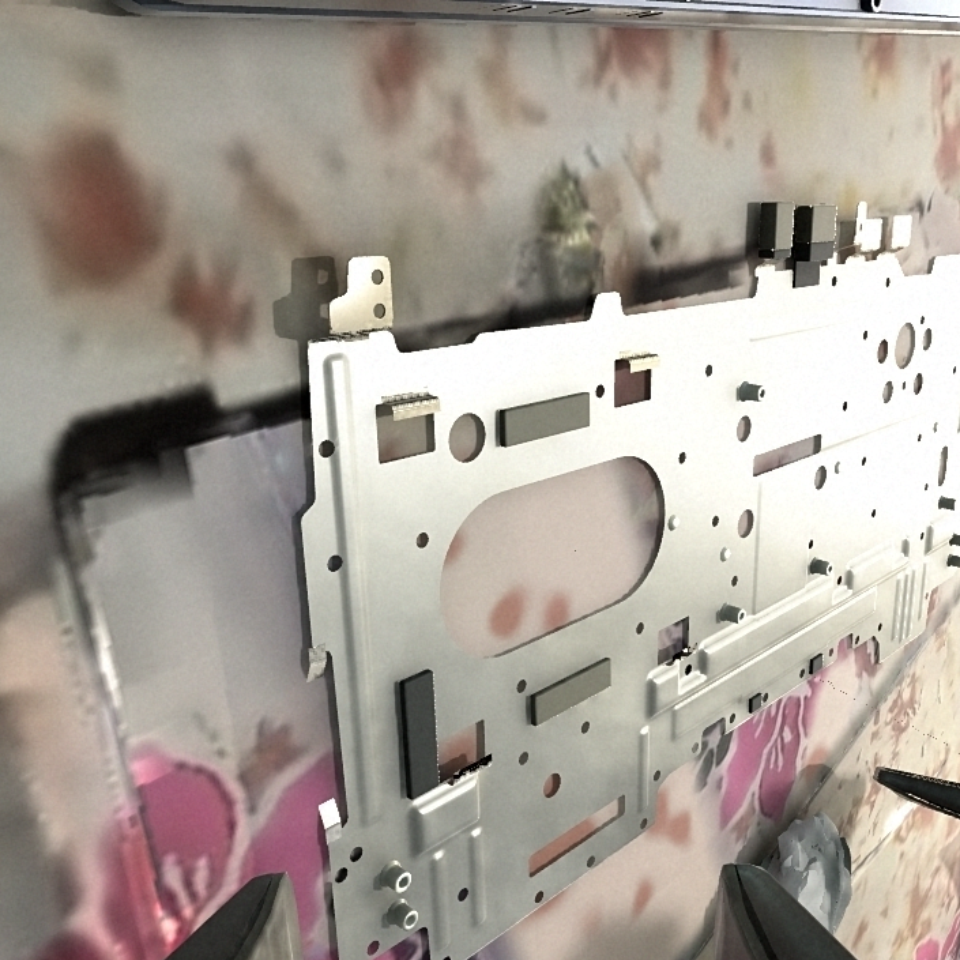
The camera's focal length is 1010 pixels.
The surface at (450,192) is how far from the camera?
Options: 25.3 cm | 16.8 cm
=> 16.8 cm
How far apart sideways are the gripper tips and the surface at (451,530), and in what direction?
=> Left by 1.0 cm.
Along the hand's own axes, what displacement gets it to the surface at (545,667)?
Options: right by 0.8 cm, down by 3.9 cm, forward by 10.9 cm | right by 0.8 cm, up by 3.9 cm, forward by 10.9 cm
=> right by 0.8 cm, down by 3.9 cm, forward by 10.9 cm
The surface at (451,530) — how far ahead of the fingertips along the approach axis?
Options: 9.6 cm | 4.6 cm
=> 9.6 cm
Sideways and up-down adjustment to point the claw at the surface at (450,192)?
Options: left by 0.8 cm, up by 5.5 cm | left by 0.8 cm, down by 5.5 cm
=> left by 0.8 cm, up by 5.5 cm
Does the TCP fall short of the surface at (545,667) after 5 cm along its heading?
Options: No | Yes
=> Yes
